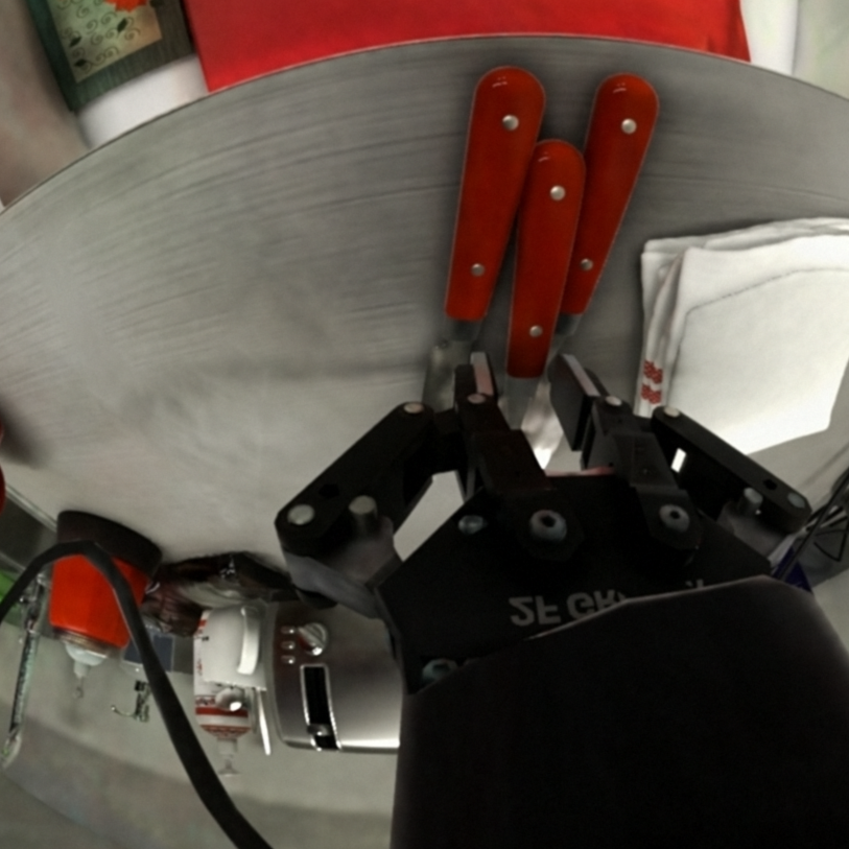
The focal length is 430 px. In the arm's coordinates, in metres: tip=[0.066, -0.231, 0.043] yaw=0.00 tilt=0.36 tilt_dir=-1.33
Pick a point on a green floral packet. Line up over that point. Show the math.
Green floral packet: at (121, 36)
Spot straight below the gripper: (518, 370)
Offset right in the image ≈ -0.233 m
Offset up in the image ≈ 0.163 m
Image right, in the arm's axes = (cos(yaw), sin(yaw)) = (cos(0.00), sin(0.00)) = (1.000, 0.000)
Image up, in the arm's axes = (-sin(yaw), cos(yaw)) = (0.000, 1.000)
Move = offset right × image right + offset up × image up = -0.233 × (1.000, 0.000) + 0.163 × (0.000, 1.000) = (-0.233, 0.163) m
Target = tip + move = (0.066, -0.231) + (-0.233, 0.163) = (-0.167, -0.068) m
Length of the move = √((-0.233)² + 0.163²) = 0.284 m
Already lined up (within 0.02 m)? 0.284 ≥ 0.02, so no
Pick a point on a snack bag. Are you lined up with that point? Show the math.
Snack bag: at (215, 580)
Spot straight below the gripper: (518, 370)
Offset right in the image ≈ -0.237 m
Offset up in the image ≈ -0.247 m
Image right, in the arm's axes = (cos(yaw), sin(yaw)) = (cos(0.00), sin(0.00)) = (1.000, 0.000)
Image up, in the arm's axes = (-sin(yaw), cos(yaw)) = (0.000, 1.000)
Move = offset right × image right + offset up × image up = -0.237 × (1.000, 0.000) + (-0.247) × (0.000, 1.000) = (-0.237, -0.247) m
Target = tip + move = (0.066, -0.231) + (-0.237, -0.247) = (-0.171, -0.478) m
Length of the move = √((-0.237)² + (-0.247)²) = 0.342 m
Lined up (within 0.02 m)? 0.342 ≥ 0.02, so no
